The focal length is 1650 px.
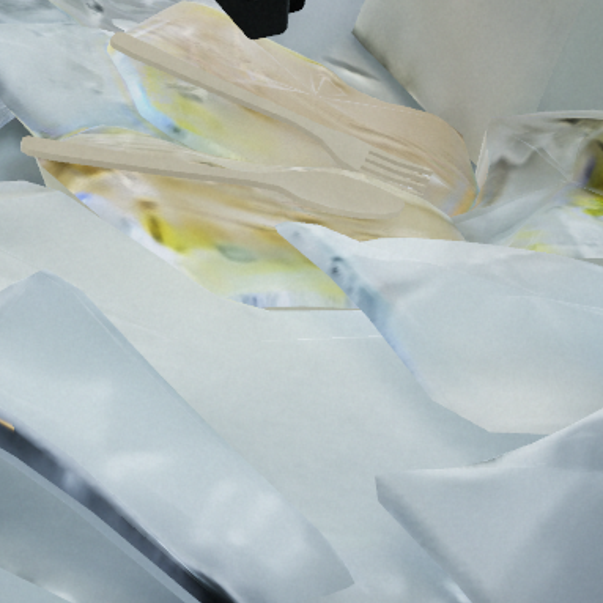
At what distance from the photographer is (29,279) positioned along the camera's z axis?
401mm

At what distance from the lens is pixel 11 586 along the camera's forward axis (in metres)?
0.333

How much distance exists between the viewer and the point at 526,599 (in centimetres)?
34.8

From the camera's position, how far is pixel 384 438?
0.416 metres

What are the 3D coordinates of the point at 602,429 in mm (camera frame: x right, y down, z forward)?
(70, 30, 388)

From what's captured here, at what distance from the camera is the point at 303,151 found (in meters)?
0.604

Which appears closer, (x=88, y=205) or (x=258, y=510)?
(x=258, y=510)

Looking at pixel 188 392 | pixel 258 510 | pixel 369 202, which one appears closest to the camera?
pixel 258 510

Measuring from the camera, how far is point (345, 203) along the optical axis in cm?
55.2

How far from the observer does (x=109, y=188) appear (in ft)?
1.708

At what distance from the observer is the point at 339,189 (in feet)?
1.837

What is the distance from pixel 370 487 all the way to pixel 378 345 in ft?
0.264

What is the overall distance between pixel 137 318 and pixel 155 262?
0.043 meters

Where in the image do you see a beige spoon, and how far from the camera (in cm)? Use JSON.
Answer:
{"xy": [353, 194], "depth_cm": 56.0}

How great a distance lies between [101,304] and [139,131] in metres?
0.146

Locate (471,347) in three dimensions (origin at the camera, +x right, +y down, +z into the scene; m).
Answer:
(0.045, 0.012, 0.440)

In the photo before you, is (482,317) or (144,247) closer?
(482,317)

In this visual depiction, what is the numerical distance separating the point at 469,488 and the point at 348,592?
0.130 feet
